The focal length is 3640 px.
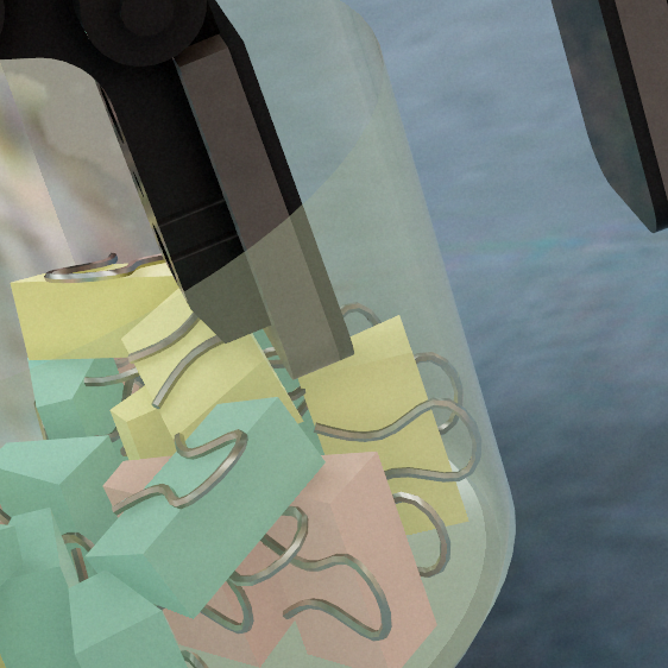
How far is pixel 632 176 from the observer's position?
36.8cm

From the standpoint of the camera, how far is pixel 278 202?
1.159 ft

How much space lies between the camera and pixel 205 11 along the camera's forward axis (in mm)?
343

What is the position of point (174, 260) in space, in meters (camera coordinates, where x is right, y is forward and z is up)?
(-0.016, 0.358, 0.007)

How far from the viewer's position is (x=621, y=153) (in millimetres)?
370

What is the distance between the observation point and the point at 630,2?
354 mm

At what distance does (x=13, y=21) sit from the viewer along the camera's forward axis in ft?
1.13

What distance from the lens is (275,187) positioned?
0.35m

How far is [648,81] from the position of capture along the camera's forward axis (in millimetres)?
358

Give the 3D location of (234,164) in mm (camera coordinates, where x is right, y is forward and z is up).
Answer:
(-10, 351, 16)

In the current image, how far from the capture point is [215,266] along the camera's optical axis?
1.177ft
